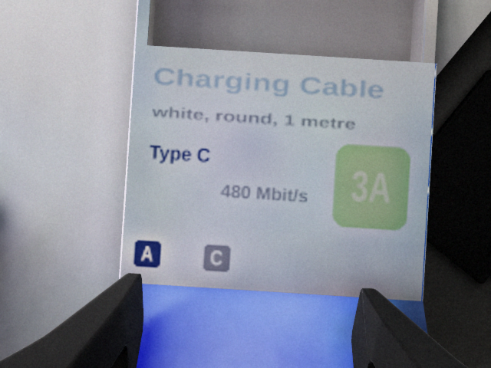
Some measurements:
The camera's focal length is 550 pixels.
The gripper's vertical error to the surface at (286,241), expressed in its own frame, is 0.5 cm up.
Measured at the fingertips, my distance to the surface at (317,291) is 2.0 cm.
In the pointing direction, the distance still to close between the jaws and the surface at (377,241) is 1.7 cm.
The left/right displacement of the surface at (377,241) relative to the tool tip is 2.9 cm to the right.
